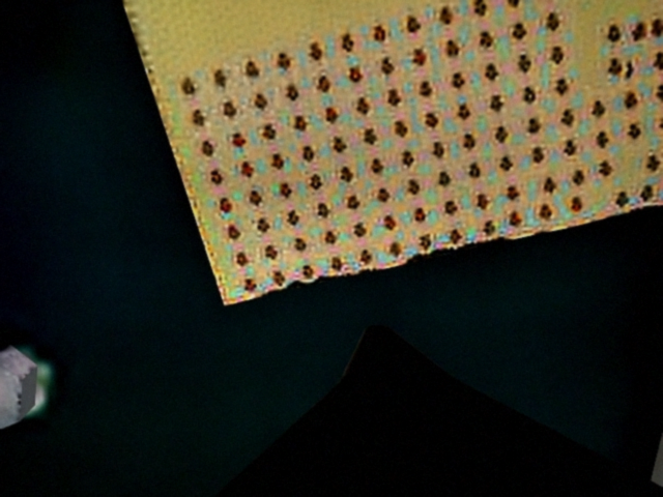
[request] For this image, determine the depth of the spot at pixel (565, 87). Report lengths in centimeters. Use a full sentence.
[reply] The distance from the camera to the spot at pixel (565, 87) comes out to 13.4 cm.
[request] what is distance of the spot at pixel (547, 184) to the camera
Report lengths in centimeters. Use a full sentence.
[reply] The z-distance from the camera to the spot at pixel (547, 184) is 14.0 cm.
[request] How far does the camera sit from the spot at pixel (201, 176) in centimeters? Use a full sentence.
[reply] Looking through the camera, the spot at pixel (201, 176) is about 13.9 cm away.
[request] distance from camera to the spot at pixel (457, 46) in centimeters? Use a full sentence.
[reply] Relative to the camera, the spot at pixel (457, 46) sits at a depth of 13.1 cm.
